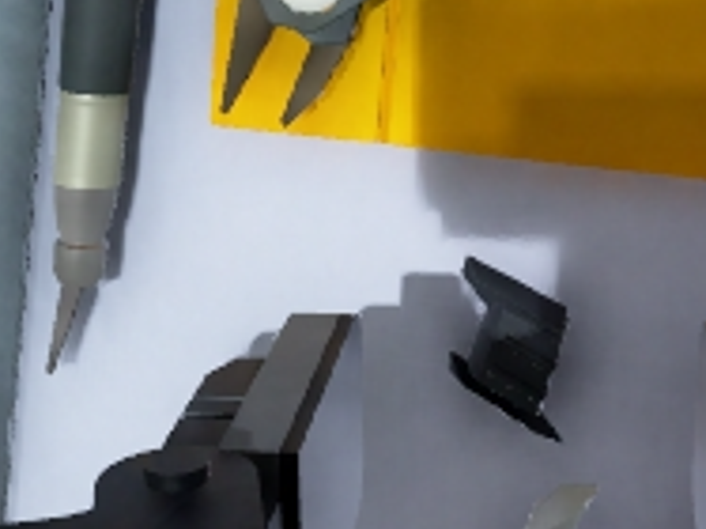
What's the camera's distance to the spot at (285, 307)?
a. 33.2 cm
b. 13.0 cm
c. 8.1 cm
d. 20.8 cm
-> d.
In this picture, how far from the camera is the flat yellow plate at (492, 13)?
a. 19.1 cm
b. 27.2 cm
-> a.
Estimate the camera's range to the spot at (643, 171).
a. 34.1 cm
b. 59.9 cm
c. 19.4 cm
d. 11.1 cm
-> c.
Measure how far the flat yellow plate at (492, 13) and the spot at (673, 221) are from each other.
a. 1.3 cm
b. 2.1 cm
c. 3.6 cm
d. 6.0 cm
-> c.
How far would I have to move to get from the small off-white fragment at (549, 519) to the spot at (579, 481) in a straight line?
-> 0.7 cm.
More than 36 cm between the camera and the small off-white fragment at (549, 519)?
a. No
b. Yes
-> a.
Could you tell me how far apart the spot at (285, 307) and the spot at (643, 171) really are?
a. 5.0 cm
b. 18.6 cm
c. 2.6 cm
d. 9.7 cm
-> a.
